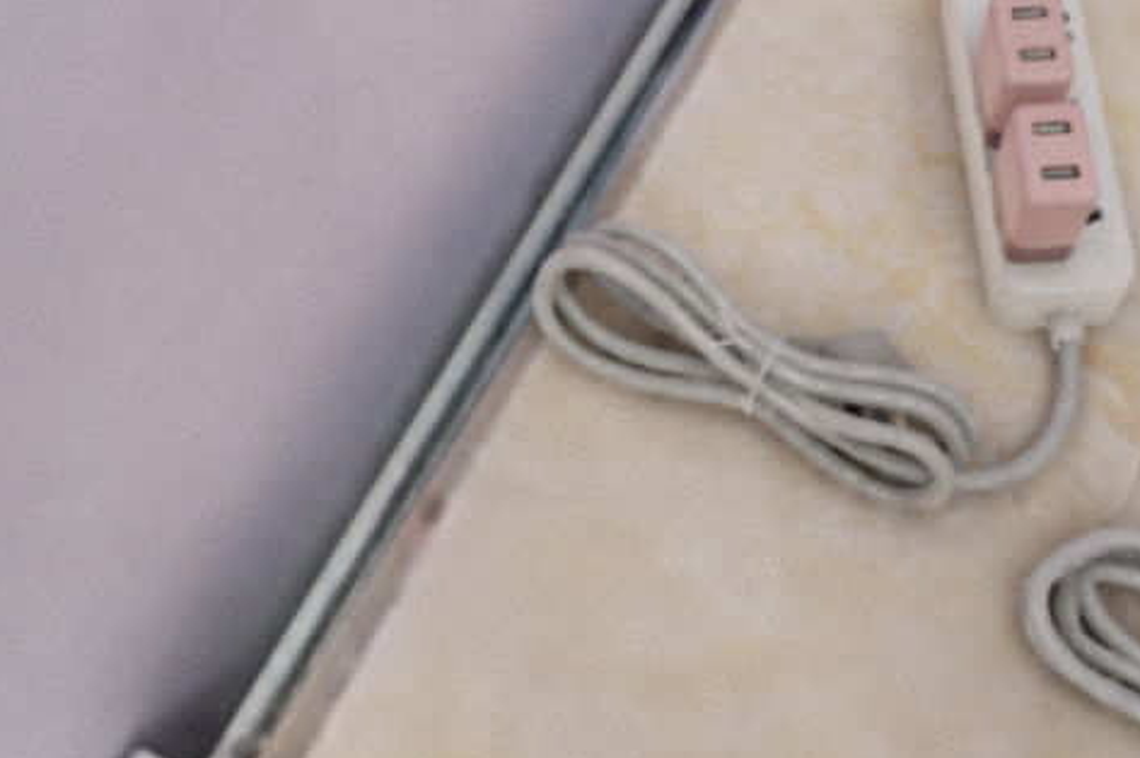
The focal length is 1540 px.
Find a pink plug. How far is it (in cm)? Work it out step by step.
Position in the image: (1025, 177)
Endpoints: (1039, 103), (1049, 262)
Apparent size = √((1049 − 1039)² + (262 − 103)²) = 159 px
Real size ≈ 5.8 cm
Distance from the camera = focal length × real size / apparent size = 1540 × 5.8 / 159 = 56.2 cm
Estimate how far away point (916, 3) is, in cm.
65.1
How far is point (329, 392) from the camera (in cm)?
56.7
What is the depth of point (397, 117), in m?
0.53
